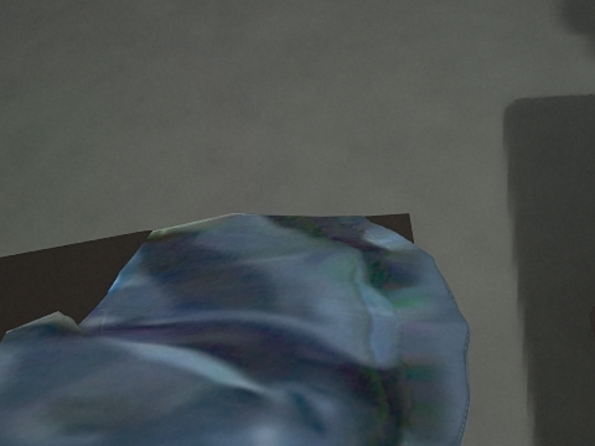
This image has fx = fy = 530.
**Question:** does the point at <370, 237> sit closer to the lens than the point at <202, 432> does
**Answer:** no

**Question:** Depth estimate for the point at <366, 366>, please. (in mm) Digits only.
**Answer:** 375

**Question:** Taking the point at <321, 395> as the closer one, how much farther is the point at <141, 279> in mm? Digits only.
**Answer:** 195

